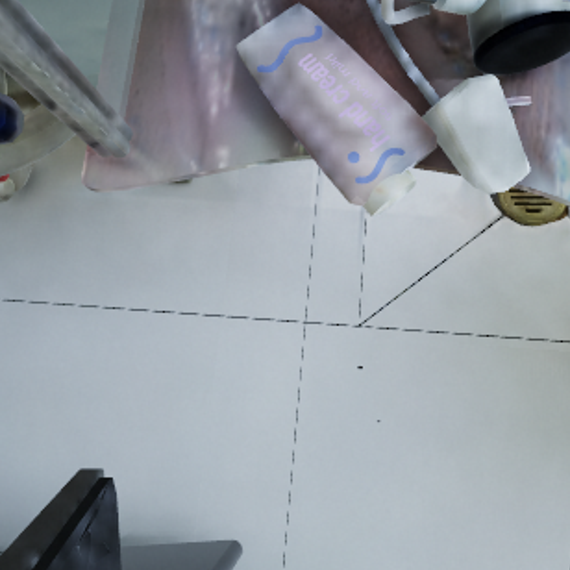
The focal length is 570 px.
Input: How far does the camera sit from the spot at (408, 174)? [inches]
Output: 12.5 inches
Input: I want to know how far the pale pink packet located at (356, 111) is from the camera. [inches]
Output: 12.4 inches
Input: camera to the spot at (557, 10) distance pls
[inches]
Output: 10.6 inches
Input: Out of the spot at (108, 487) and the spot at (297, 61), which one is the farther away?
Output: the spot at (297, 61)
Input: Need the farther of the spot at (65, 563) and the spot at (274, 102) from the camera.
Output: the spot at (274, 102)
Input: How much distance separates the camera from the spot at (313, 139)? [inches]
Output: 12.6 inches
